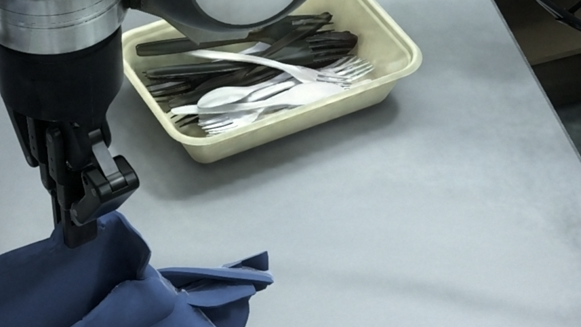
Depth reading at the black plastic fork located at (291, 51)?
1.58 m
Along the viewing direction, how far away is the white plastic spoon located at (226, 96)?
1.53 m
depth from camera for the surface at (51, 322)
1.27 m
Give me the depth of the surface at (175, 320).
1.27 m
